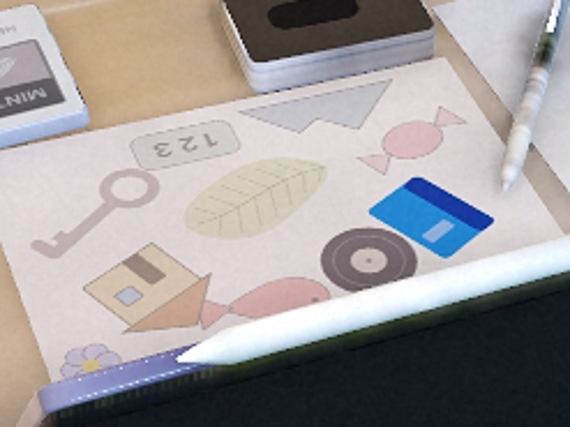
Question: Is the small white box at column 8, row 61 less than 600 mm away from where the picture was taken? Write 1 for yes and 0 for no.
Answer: 0

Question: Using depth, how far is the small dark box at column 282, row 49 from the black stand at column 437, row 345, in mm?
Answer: approx 237 mm

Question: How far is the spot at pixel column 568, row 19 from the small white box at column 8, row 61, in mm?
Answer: Just about 258 mm.

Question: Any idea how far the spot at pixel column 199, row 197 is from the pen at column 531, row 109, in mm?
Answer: About 150 mm apart.

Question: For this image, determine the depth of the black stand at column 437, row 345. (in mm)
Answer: Estimated at 708 mm.

